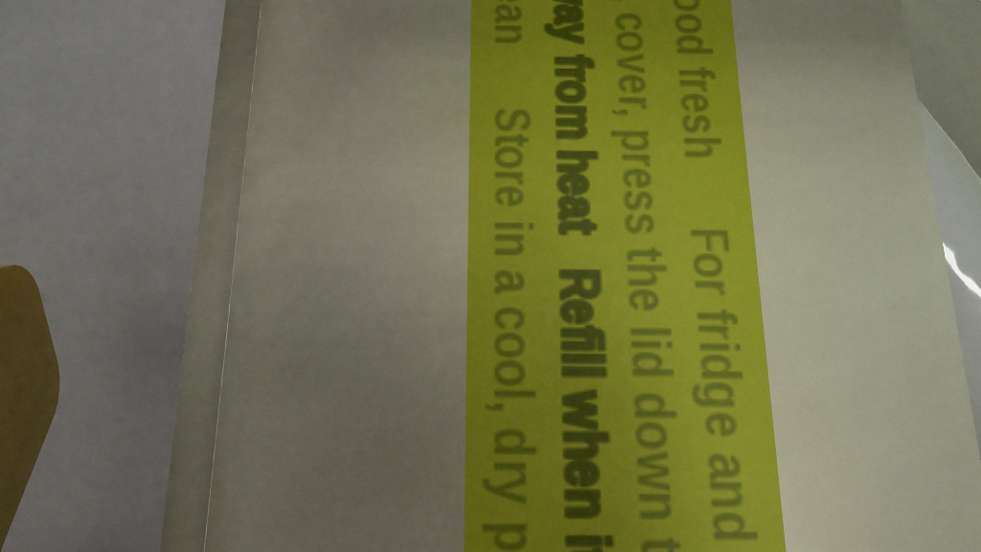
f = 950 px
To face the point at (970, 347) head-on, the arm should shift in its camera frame down.
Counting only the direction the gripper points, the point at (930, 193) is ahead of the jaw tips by 15 millimeters.
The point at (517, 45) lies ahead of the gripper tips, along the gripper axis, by 27 millimeters.
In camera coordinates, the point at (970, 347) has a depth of 179 millimeters.
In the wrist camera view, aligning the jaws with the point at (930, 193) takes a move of 37 millimeters to the right and 6 millimeters up.
